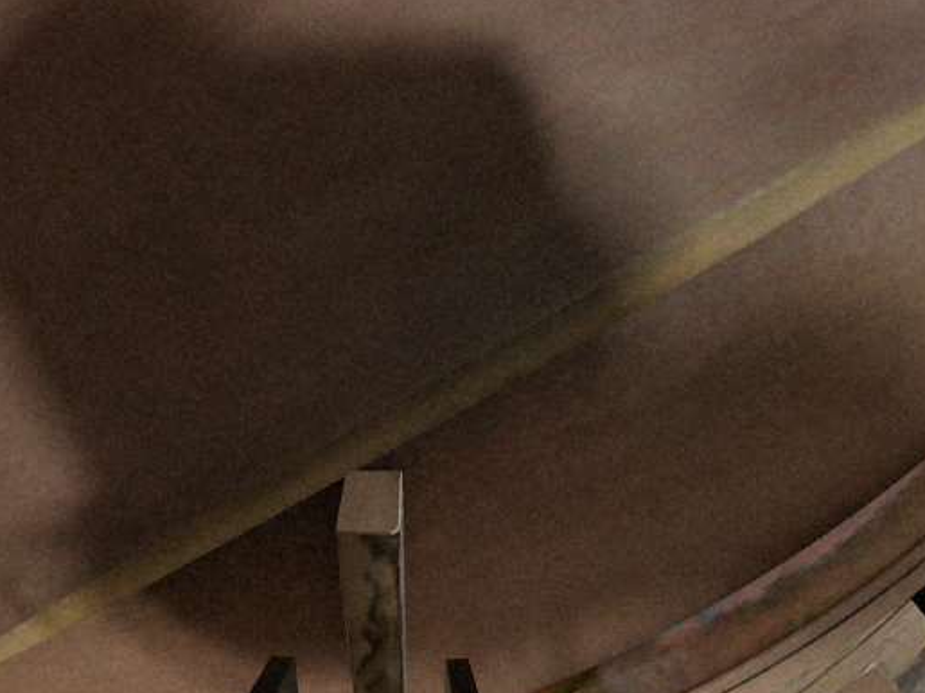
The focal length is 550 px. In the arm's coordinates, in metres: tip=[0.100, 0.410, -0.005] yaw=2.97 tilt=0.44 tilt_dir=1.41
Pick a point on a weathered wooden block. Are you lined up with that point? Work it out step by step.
Weathered wooden block: pixel (385, 602)
Where the gripper would land: (374, 625)
Error right in the picture ≈ 0.004 m
Error up in the picture ≈ 0.011 m
Picture right, in the arm's axes = (cos(yaw), sin(yaw)) = (cos(2.97), sin(2.97)) = (-0.985, 0.171)
Picture up, in the arm's axes = (-sin(yaw), cos(yaw)) = (-0.171, -0.985)
Move = error right × picture right + error up × picture up = 0.004 × (-0.985, 0.171) + 0.011 × (-0.171, -0.985) = (-0.006, -0.010) m
Goal = tip + move = (0.100, 0.410) + (-0.006, -0.010) = (0.094, 0.400) m
Distance to move = √((-0.006)² + (-0.010)²) = 0.012 m
Lined up (within 0.02 m)? 0.012 < 0.02, so yes
